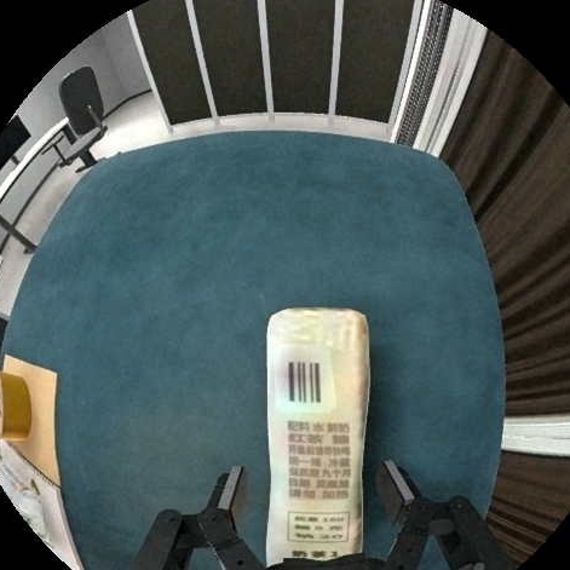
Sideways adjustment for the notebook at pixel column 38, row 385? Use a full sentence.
The TCP must translate sideways to align with the notebook at pixel column 38, row 385, by 33.0 centimeters to the left.
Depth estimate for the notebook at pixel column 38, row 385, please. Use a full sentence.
The distance from the camera to the notebook at pixel column 38, row 385 is 15.6 centimeters.
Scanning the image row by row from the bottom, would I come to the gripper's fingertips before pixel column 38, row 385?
Yes.
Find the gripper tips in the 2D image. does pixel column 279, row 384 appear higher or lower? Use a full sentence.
In the 2D image, pixel column 279, row 384 appears higher than the gripper tips.
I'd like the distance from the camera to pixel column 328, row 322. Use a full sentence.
The image puts pixel column 328, row 322 at a depth of 12.3 centimeters.
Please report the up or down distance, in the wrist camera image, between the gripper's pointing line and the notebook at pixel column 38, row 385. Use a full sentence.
In the wrist view, the vertical jog that puts the tool tip in line with the notebook at pixel column 38, row 385 is 0.4 centimeters up.
